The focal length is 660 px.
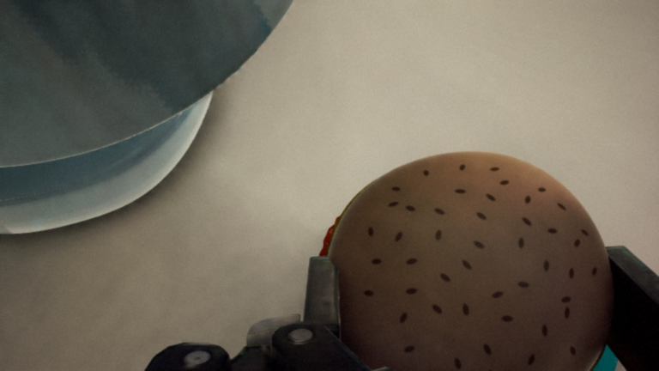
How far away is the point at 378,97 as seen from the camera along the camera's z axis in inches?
10.63

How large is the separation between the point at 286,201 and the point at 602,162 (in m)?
0.124

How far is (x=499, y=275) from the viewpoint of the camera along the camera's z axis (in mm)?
141

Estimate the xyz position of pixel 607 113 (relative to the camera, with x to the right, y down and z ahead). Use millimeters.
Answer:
(111, -29, 264)

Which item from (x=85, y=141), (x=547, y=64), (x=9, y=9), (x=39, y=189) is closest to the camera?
(x=9, y=9)

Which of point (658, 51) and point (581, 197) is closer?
point (581, 197)

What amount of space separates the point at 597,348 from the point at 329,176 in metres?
0.132

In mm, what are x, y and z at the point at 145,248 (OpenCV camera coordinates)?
(-70, 24, 251)

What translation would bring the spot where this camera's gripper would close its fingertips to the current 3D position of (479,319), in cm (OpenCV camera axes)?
(-0.2, 0.4, -3.3)

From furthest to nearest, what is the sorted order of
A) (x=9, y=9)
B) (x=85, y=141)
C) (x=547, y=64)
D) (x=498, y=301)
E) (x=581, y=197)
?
(x=547, y=64) → (x=581, y=197) → (x=498, y=301) → (x=85, y=141) → (x=9, y=9)

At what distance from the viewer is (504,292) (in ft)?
0.460

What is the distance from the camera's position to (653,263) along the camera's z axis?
0.243 meters

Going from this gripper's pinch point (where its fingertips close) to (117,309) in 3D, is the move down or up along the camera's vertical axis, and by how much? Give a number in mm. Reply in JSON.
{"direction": "down", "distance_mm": 22}

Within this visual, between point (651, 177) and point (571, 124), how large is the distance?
0.036 metres

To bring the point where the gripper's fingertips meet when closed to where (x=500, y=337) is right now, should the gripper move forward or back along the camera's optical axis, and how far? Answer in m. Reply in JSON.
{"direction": "back", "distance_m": 0.033}

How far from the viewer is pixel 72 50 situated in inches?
3.37

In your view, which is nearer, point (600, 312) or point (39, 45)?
point (39, 45)

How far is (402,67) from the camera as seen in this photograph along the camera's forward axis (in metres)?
0.275

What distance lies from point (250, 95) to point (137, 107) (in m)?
0.169

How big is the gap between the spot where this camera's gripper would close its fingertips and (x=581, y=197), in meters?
0.103

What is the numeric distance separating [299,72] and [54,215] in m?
0.111

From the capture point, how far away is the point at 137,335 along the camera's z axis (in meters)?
0.239

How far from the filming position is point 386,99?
270 millimetres

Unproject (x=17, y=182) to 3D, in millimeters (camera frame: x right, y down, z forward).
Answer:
(-101, -1, 215)

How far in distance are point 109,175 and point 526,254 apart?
0.137 meters

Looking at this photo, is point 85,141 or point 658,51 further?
point 658,51

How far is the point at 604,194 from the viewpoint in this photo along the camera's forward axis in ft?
0.829
